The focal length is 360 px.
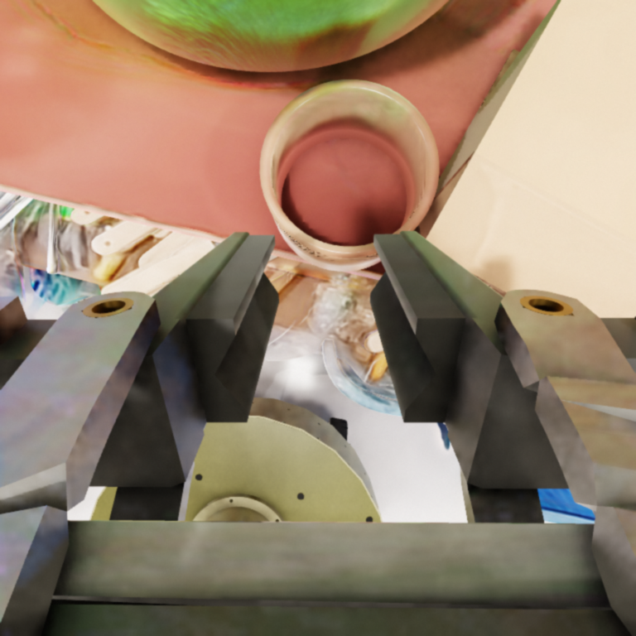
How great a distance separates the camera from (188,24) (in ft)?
0.510

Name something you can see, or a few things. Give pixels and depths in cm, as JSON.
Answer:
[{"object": "tape roll", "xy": [305, 114], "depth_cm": 17.8}]

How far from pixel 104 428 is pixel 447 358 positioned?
0.049 meters

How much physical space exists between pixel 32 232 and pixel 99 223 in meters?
0.108

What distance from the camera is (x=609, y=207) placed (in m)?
0.123

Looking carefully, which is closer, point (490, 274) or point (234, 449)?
point (490, 274)

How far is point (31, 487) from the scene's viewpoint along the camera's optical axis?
23 millimetres

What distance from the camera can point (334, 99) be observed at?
0.176 meters

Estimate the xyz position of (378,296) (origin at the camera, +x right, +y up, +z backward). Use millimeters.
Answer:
(18, 6, -104)

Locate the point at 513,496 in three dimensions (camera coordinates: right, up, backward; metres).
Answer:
(0.029, -0.027, -0.054)

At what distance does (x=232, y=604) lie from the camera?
0.024 m

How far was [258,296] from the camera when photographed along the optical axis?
0.096 meters

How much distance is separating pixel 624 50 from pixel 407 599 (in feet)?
0.590

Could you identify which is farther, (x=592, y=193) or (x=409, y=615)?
(x=592, y=193)

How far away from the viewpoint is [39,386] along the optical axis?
0.032 m

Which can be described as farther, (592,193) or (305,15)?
(305,15)

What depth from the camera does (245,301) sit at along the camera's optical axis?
6.5cm
